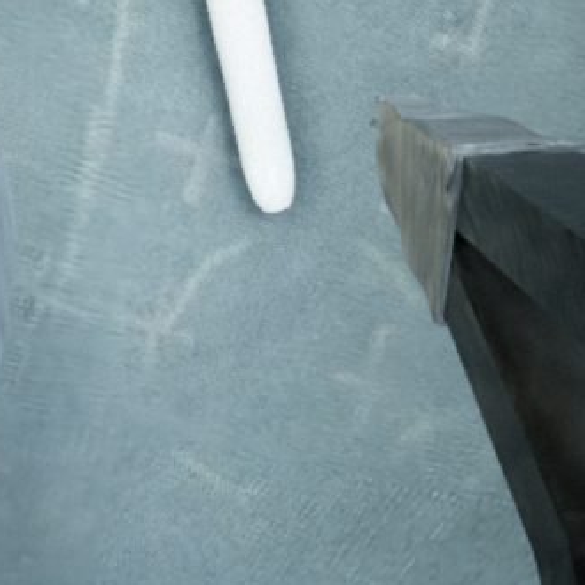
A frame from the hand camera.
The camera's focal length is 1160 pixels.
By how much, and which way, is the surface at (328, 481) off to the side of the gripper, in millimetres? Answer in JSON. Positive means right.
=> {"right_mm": 37}
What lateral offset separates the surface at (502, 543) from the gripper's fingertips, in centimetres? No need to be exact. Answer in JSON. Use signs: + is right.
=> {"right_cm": 8}
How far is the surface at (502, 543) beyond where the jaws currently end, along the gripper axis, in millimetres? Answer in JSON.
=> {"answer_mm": 40}
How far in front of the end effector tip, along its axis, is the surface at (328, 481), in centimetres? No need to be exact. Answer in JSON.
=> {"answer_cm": 5}
